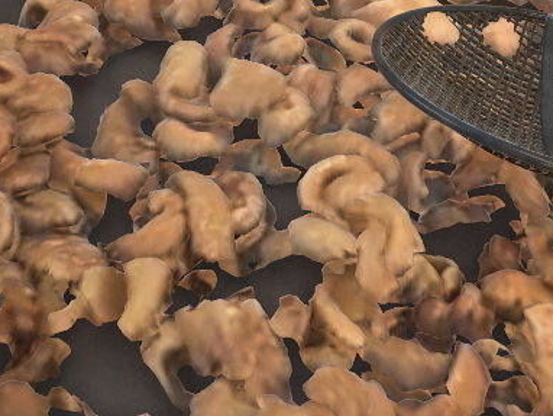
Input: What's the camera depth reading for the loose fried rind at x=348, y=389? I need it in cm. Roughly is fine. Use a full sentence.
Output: The camera is separated from the loose fried rind at x=348, y=389 by 30 cm.
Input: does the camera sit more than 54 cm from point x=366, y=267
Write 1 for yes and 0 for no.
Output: 0
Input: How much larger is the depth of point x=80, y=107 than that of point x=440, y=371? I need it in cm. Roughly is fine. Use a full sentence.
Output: Point x=80, y=107 sits deeper in the scene than point x=440, y=371, by 8 cm.
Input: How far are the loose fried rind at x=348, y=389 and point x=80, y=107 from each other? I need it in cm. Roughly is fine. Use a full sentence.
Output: The actual distance between the loose fried rind at x=348, y=389 and point x=80, y=107 is close to 20 cm.
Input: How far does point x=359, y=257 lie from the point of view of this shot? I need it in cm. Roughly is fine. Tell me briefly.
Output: Looking through the camera, point x=359, y=257 is about 33 cm away.
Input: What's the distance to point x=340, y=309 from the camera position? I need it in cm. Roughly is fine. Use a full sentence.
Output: From where the picture was taken, point x=340, y=309 is about 33 cm away.
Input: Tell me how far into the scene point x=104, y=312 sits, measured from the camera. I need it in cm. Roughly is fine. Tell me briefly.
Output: The range from the camera to point x=104, y=312 is 31 cm.
